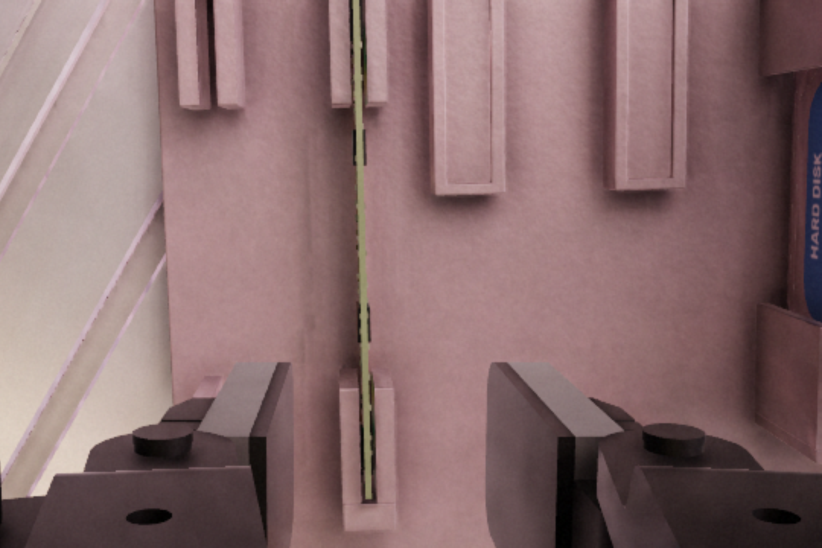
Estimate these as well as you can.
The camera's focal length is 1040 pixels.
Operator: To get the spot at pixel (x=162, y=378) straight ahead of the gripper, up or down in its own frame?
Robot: down
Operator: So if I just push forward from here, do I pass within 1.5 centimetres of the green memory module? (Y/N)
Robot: N
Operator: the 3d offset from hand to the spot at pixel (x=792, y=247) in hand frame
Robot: 11.7 centimetres right; 1.0 centimetres up; 15.9 centimetres forward
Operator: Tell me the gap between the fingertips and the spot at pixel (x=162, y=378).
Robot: 18.3 centimetres
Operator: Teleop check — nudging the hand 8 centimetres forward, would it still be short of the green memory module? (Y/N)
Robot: Y
